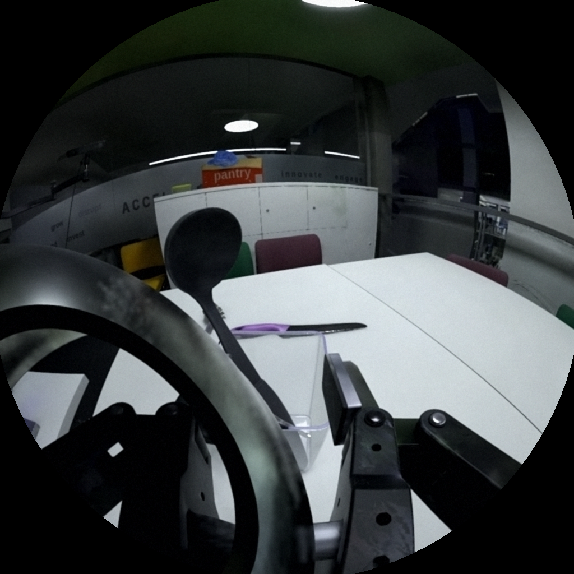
hey which is further back, the black ladle at (197,258) or the silver ladle at (242,421) Answer: In this photo, of the black ladle at (197,258) and the silver ladle at (242,421), the more distant one is the black ladle.
hey which is further back, point (373,475) or point (482,361) Answer: In this photo, of point (373,475) and point (482,361), the more distant one is point (482,361).
hey which is further back, point (437,301) or point (498,366) Answer: In this photo, of point (437,301) and point (498,366), the more distant one is point (437,301).
